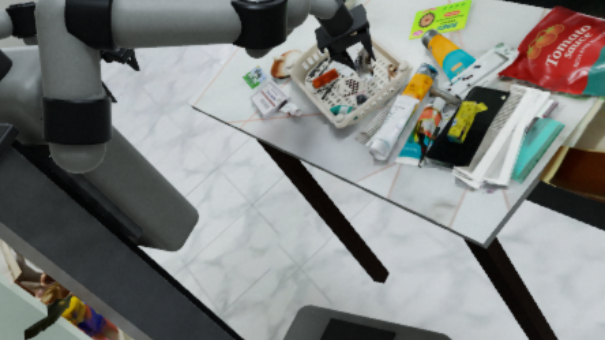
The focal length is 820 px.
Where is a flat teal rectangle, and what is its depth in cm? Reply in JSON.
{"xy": [526, 160], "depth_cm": 128.1}
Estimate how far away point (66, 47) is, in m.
1.10
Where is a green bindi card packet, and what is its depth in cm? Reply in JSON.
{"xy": [446, 21], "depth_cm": 159.2}
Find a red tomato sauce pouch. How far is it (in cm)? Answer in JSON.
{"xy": [589, 59], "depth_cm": 132.2}
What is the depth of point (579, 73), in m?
1.32
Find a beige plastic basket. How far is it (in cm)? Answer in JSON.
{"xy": [384, 58], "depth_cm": 162.2}
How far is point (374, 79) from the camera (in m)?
1.60
